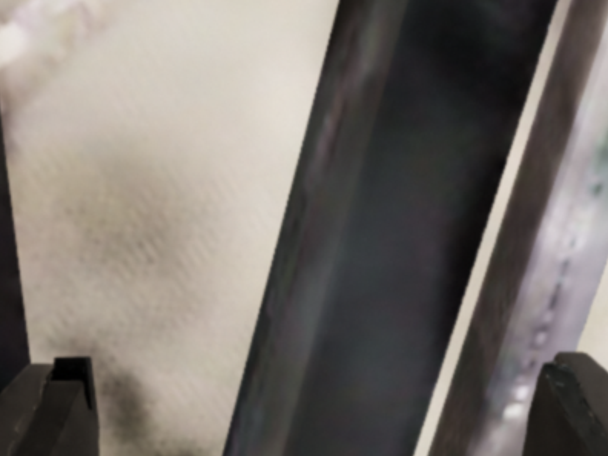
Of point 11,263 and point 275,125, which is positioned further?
point 275,125

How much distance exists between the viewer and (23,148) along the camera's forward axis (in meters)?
0.181

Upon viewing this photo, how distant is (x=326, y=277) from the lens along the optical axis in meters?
0.184

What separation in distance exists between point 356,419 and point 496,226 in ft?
0.155

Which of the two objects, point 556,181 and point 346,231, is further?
point 556,181

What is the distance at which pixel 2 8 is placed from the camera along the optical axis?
17.2cm

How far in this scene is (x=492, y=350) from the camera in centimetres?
21.3

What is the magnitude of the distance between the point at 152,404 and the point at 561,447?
0.418ft

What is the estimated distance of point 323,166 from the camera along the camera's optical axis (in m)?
0.189

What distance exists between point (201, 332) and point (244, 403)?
0.015 metres

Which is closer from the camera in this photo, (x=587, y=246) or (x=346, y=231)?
(x=346, y=231)

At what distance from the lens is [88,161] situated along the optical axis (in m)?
0.185

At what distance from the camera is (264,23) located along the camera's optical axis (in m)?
0.187

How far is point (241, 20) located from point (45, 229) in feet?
0.148

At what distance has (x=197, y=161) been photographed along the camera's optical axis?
19.2cm

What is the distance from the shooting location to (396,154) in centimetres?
17.7

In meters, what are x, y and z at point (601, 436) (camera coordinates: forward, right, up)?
(0.083, 0.021, -0.015)

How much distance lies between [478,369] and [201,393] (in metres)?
0.051

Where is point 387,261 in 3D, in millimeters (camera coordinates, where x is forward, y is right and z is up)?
(184, 13, -5)

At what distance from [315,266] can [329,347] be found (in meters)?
0.013

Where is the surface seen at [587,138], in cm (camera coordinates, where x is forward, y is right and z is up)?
(19.8, 4.8, 1.5)
